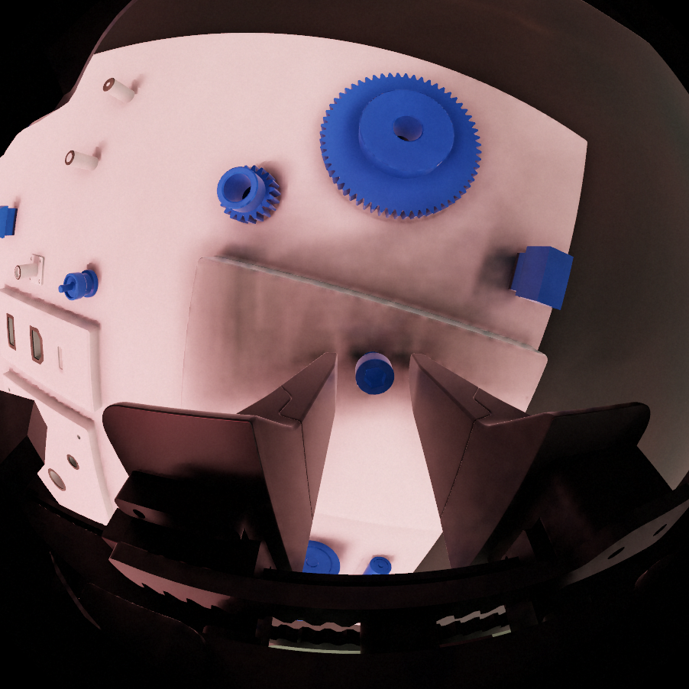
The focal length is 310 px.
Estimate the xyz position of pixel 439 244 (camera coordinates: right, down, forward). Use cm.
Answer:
(3.8, -4.0, 11.6)

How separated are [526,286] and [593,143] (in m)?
0.106

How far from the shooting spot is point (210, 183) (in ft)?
0.364

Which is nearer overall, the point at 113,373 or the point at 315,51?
the point at 315,51

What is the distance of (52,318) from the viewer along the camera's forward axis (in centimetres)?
11.9

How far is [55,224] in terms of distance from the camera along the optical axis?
11.4 centimetres

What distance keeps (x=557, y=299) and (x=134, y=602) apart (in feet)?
0.462

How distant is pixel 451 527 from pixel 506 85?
0.183 m

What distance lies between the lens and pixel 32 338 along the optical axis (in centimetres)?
12.4

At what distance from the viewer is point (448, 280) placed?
0.120m

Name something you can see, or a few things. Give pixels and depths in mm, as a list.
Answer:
- blue block (538, 263): 96 mm
- large blue gear (405, 173): 94 mm
- small blue cylinder (374, 376): 107 mm

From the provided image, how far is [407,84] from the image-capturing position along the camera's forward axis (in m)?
0.089

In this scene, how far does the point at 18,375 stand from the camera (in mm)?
141

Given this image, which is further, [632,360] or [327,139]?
[632,360]

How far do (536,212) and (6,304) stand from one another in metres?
0.312

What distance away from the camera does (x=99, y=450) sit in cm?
15.1

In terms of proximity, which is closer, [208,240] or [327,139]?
[327,139]

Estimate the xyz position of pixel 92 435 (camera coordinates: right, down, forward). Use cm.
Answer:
(-15.7, 5.7, 14.4)
